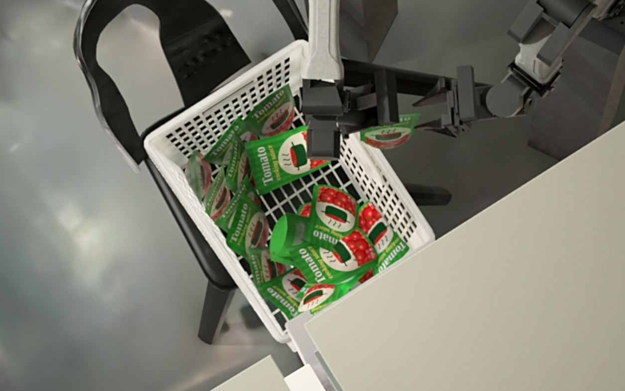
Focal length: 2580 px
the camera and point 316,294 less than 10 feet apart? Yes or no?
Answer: No.
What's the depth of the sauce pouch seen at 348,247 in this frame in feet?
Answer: 16.3 feet.
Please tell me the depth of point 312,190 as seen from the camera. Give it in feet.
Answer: 16.7 feet.
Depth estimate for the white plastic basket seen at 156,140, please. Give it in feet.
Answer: 15.9 feet.
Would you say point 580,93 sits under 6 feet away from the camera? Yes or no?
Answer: No.
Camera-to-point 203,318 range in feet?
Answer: 17.5 feet.
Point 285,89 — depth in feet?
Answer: 16.3 feet.
